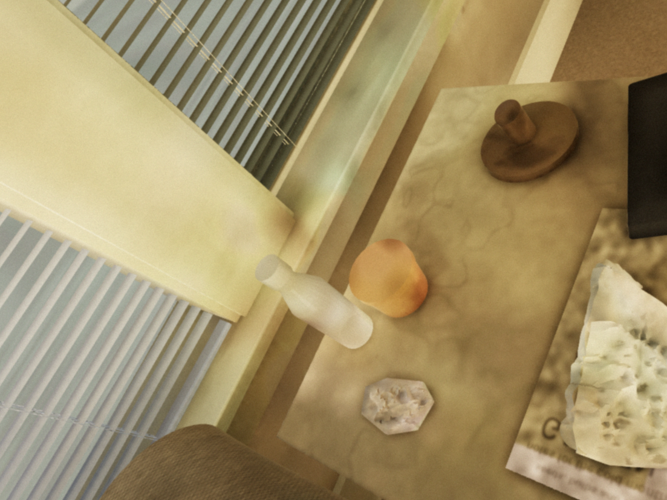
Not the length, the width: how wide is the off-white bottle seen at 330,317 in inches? About 1.6 in.
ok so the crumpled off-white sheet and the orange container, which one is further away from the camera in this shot The orange container.
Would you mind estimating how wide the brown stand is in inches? About 3.9 in.
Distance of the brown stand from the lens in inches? About 18.3 in.
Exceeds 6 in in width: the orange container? No.
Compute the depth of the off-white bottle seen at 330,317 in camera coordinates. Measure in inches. About 16.6 in.
